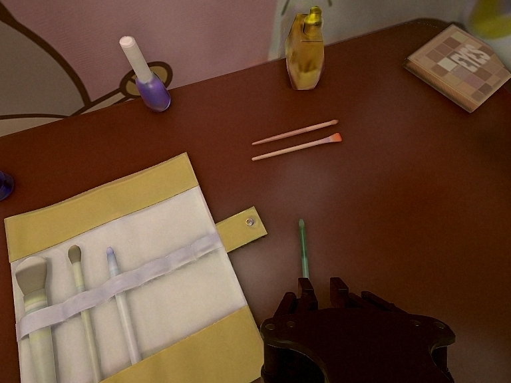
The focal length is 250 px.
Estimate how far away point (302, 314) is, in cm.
12.8
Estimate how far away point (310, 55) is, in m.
0.274
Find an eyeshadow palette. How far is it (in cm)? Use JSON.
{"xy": [462, 65], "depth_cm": 31.3}
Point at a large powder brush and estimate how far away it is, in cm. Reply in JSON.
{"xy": [27, 274], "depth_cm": 21.9}
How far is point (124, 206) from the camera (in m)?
0.253
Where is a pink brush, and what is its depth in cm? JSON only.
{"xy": [299, 131], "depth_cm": 28.9}
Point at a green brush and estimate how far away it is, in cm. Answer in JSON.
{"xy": [302, 225], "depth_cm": 24.5}
